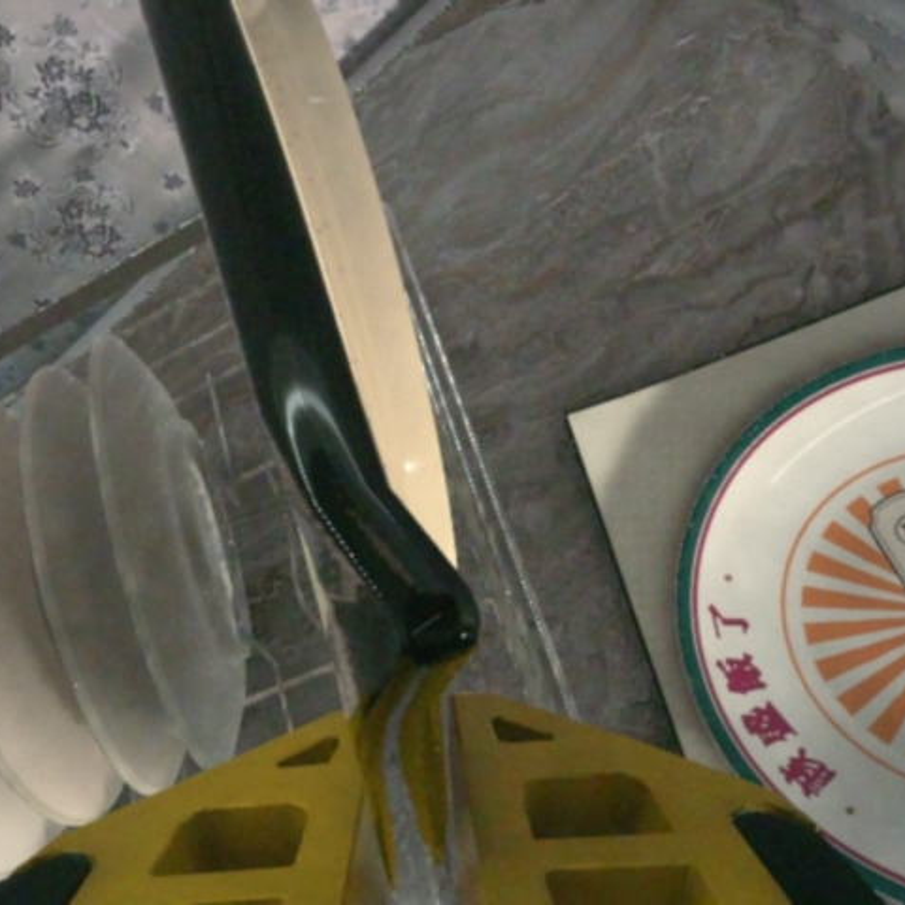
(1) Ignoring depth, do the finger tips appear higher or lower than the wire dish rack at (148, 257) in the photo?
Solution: lower
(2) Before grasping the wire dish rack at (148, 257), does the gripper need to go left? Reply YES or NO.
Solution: YES
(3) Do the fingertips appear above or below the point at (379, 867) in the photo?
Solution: above
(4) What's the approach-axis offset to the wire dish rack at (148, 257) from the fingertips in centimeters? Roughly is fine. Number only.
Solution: 32
